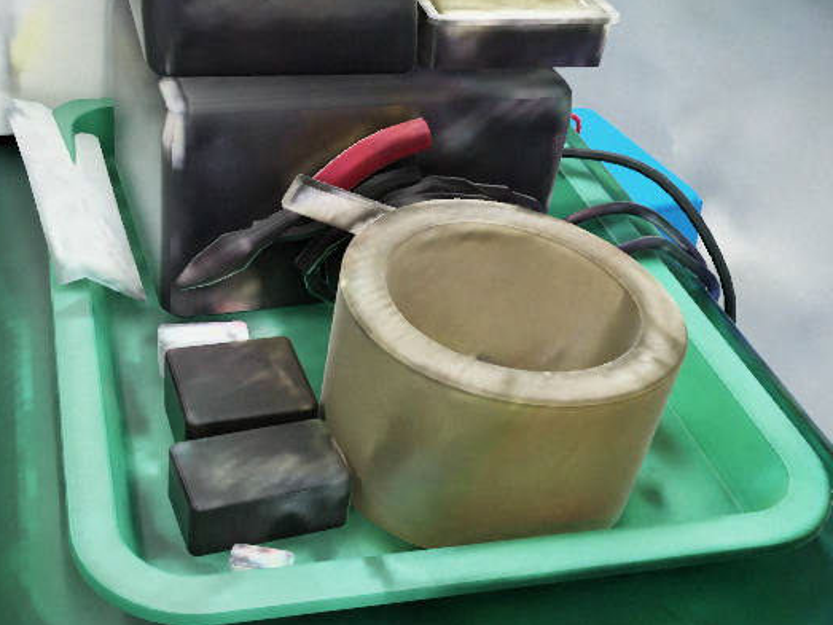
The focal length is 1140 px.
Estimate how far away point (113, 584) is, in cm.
27.4
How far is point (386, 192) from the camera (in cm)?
36.7
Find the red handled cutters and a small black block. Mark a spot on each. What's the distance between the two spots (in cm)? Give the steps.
Red handled cutters: pixel (384, 150), depth ≈ 35.5 cm
Small black block: pixel (311, 474), depth ≈ 31.2 cm
Offset in the image plane ≈ 9.9 cm
Depth offset = 35.5 - 31.2 = 4.3 cm
Total distance = sqrt(offset in the image plane^2 + depth offset^2) = sqrt(9.9^2 + 4.3^2) = 10.8 cm
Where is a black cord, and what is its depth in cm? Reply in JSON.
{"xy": [701, 227], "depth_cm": 42.5}
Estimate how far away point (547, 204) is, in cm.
40.8
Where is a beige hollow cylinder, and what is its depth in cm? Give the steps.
Location: (548, 385)
Edges: (326, 354), (664, 408)
Size in pixels = sqrt((664 - 326)^2 + (408 - 354)^2) = 342 px
Physical size ≈ 9.2 cm
Distance = focal length * physical size / size in pixels = 1140 * 9.2 / 342 = 30.7 cm
